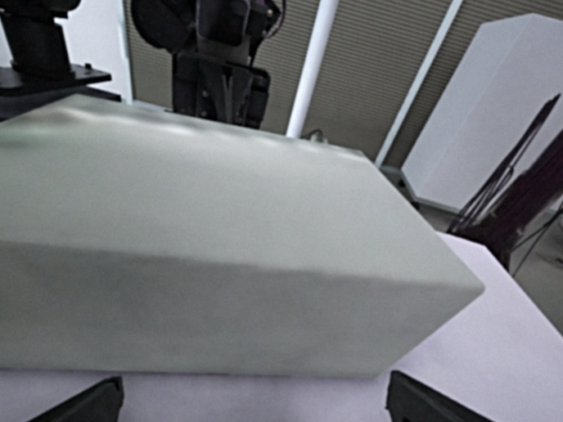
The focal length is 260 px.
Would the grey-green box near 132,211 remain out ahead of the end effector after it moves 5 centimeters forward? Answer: No
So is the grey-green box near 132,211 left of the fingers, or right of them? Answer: Left
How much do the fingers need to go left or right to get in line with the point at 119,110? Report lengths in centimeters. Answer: Left: 8.9 centimeters
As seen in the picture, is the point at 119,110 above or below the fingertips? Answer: Above
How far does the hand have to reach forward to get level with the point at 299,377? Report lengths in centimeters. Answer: About 4.4 centimeters
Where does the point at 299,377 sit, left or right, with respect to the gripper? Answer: Right
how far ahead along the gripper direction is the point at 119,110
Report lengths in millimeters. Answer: About 120 millimeters
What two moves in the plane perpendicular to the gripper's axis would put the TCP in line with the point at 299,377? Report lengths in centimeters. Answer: Right: 2.3 centimeters, then down: 3.8 centimeters
